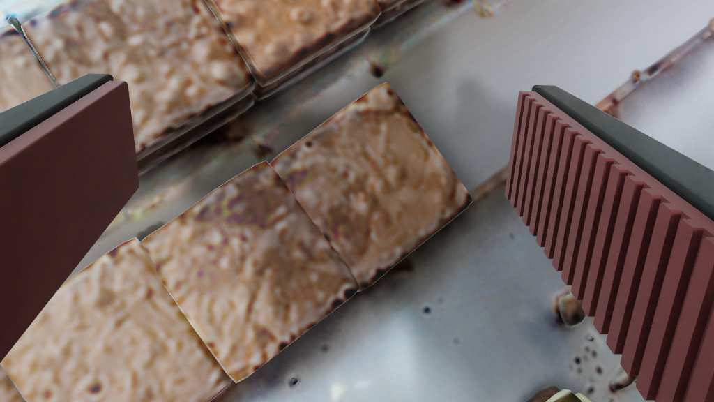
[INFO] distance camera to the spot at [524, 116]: 11.0 centimetres
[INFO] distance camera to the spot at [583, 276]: 8.4 centimetres
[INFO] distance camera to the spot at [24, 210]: 7.4 centimetres
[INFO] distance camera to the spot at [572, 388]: 24.9 centimetres
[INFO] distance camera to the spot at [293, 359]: 22.7 centimetres
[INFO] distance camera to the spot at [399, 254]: 21.8 centimetres
